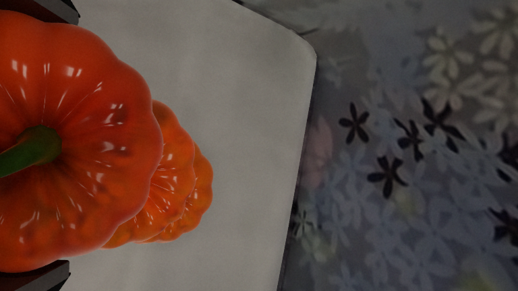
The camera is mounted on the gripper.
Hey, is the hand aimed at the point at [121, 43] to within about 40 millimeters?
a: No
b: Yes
a
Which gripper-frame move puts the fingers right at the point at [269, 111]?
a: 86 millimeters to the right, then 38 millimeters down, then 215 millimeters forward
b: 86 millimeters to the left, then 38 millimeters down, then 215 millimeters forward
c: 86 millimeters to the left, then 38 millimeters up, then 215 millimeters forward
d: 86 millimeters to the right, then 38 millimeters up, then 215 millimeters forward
d
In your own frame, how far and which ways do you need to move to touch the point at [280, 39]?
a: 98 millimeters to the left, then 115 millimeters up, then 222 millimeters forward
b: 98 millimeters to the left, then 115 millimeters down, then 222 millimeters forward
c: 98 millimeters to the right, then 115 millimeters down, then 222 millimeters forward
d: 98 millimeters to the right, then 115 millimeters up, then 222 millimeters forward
d
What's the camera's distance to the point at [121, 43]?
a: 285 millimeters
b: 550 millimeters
a
